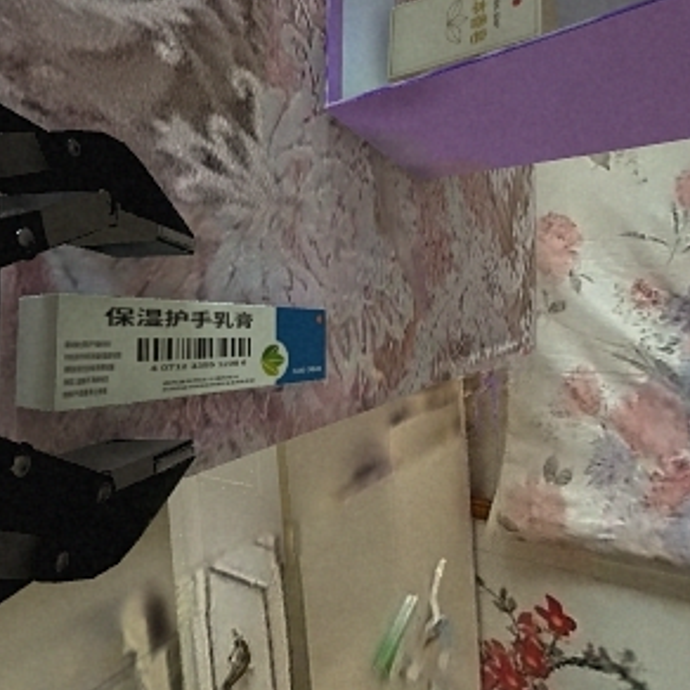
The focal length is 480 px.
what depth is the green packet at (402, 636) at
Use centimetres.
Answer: 75.4 cm
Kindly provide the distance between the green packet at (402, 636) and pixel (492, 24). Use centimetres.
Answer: 79.0 cm
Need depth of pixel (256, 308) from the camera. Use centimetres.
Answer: 19.3 cm
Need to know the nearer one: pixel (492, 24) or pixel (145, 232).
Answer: Pixel (145, 232)
